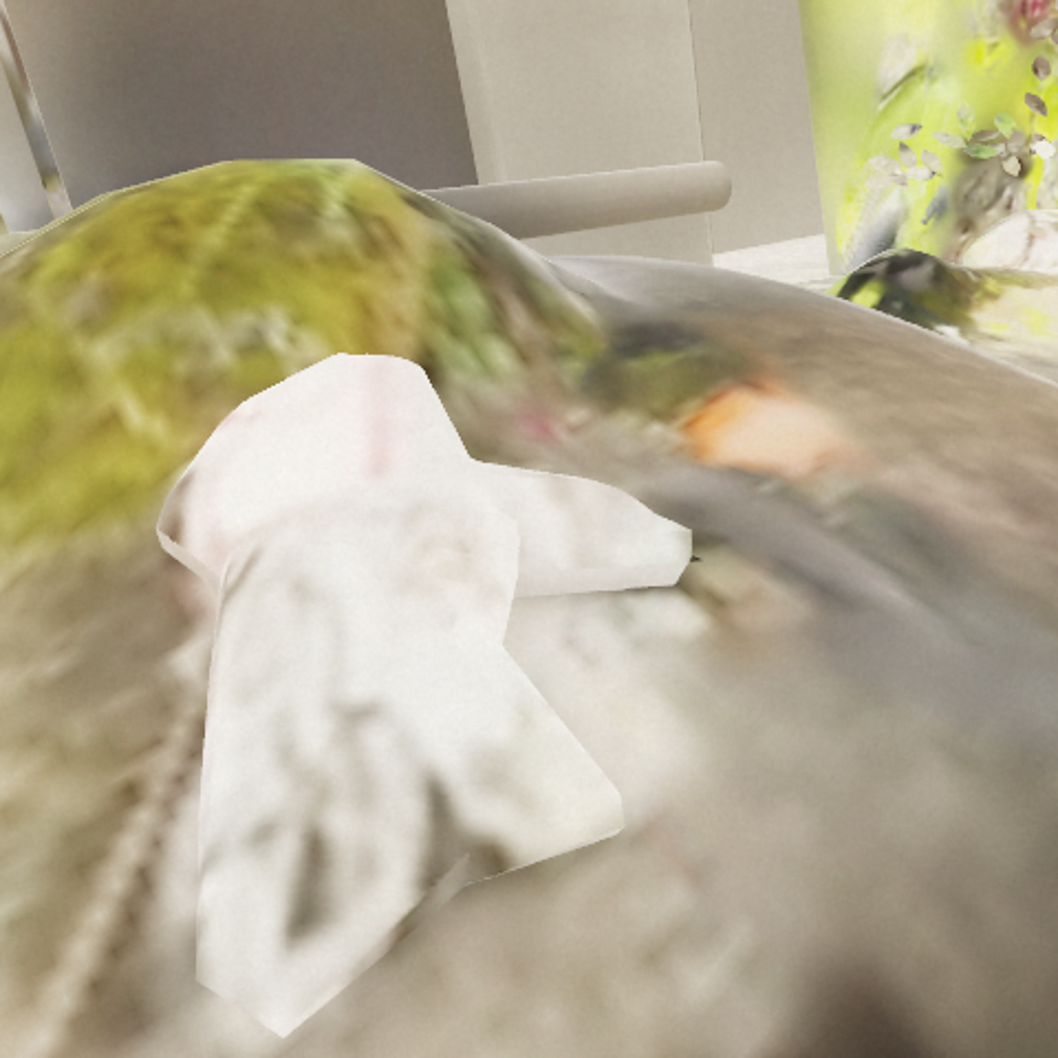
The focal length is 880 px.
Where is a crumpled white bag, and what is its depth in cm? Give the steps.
Position in the image: (446, 748)
Edge pixels: (200, 983), (513, 467)
Size in pixels = sqrt((513 - 200)^2 + (983 - 467)^2) = 604 px
Actual size: about 13.6 cm
Distance from the camera = focal length * actual size / size in pixels = 880 * 13.6 / 604 = 19.8 cm
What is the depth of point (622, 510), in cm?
24.4
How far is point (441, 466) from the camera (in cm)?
24.3
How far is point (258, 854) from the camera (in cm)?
17.6
